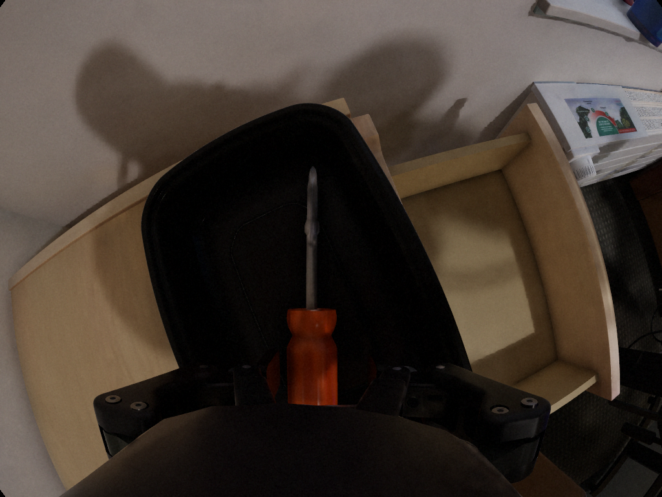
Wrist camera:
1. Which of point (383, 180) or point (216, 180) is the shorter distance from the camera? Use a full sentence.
Of point (383, 180) and point (216, 180), the shallower in depth is point (383, 180).
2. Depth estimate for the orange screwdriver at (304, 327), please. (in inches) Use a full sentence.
From where the picture was taken, the orange screwdriver at (304, 327) is about 5.8 in away.
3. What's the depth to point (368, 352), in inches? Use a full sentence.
From the viewpoint of this photo, point (368, 352) is 5.9 in away.
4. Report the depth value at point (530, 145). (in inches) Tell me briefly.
The depth at point (530, 145) is 10.8 in.
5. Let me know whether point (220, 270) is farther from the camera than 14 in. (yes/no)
no
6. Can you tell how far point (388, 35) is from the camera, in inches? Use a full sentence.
Relative to the camera, point (388, 35) sits at a depth of 8.9 in.
